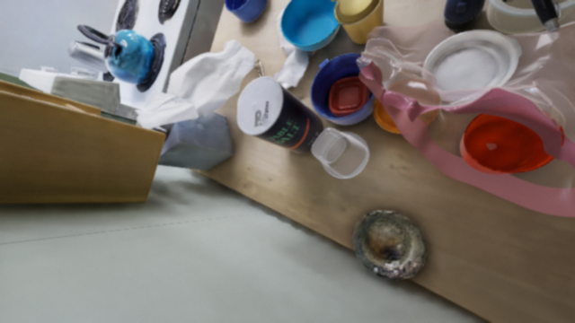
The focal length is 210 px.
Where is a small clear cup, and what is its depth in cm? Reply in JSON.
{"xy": [332, 144], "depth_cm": 29.2}
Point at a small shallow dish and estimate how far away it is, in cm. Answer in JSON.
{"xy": [391, 244], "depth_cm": 29.6}
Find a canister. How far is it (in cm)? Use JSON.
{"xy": [288, 126], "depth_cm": 29.7}
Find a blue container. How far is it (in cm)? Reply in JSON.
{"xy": [338, 68], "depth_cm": 35.9}
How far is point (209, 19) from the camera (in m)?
0.795
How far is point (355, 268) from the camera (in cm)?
29.9
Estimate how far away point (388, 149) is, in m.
0.324
